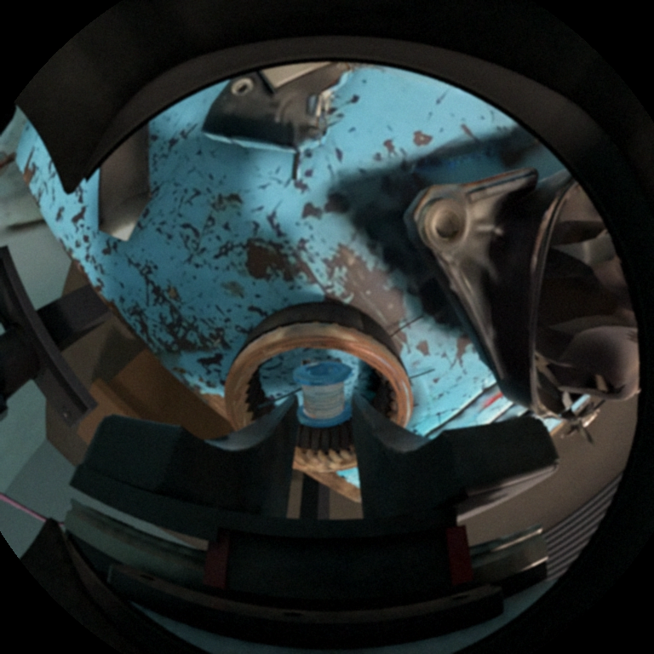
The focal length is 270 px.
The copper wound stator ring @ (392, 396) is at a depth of 13.6 cm.
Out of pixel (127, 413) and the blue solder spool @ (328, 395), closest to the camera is the blue solder spool @ (328, 395).
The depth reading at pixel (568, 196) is 7.7 cm.
